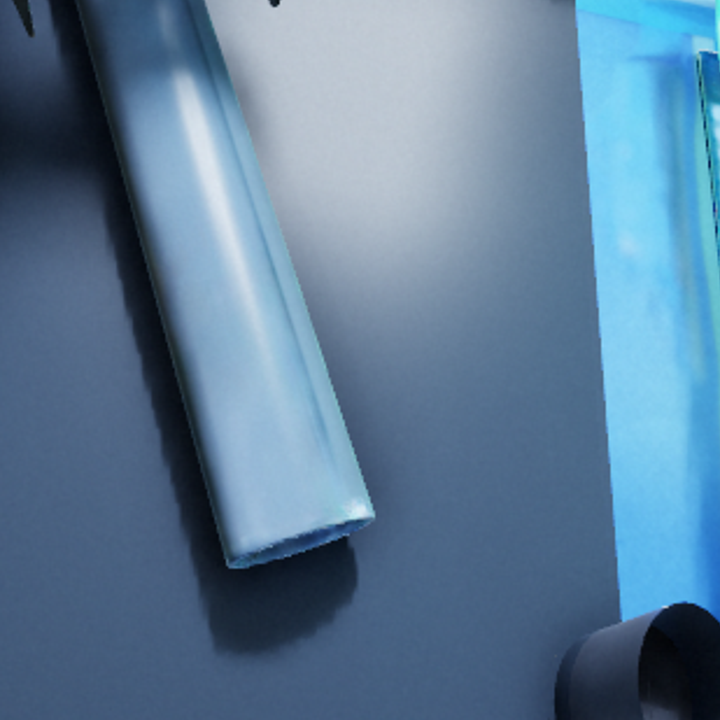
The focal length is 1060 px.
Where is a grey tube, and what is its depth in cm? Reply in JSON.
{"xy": [264, 439], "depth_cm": 22.6}
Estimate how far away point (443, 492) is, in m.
0.256
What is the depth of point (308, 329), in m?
0.246
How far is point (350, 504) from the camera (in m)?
0.227
